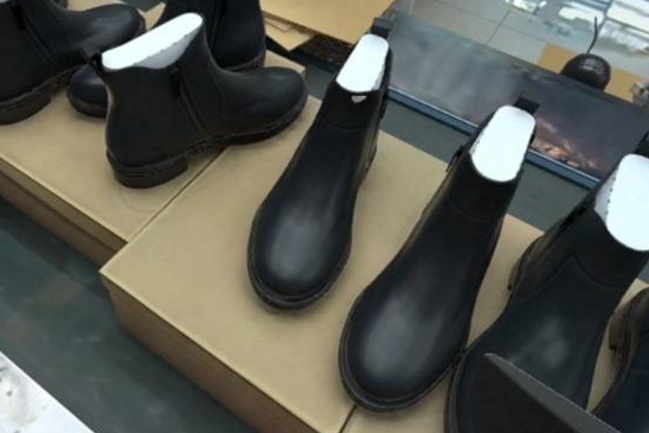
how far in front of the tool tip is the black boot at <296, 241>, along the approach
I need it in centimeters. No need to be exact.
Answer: Approximately 31 cm.
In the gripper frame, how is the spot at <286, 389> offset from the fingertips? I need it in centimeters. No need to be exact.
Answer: You'd move 3 cm right, 25 cm down and 23 cm forward.
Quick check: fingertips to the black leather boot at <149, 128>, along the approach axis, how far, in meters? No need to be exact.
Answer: Still 0.39 m.
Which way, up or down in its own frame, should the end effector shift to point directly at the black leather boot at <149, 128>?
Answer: Move down.
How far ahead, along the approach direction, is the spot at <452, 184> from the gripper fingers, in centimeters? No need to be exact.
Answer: About 29 cm, forward only.
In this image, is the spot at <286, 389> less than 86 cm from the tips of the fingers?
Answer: yes
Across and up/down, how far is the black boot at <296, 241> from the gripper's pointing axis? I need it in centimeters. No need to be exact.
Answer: Shift 4 cm right and 16 cm down.
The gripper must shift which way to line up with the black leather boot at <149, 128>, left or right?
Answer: Should be left.
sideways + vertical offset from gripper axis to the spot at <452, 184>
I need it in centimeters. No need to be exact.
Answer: To line the gripper up with the spot at <452, 184> in its own frame, it should move 16 cm right and 9 cm down.
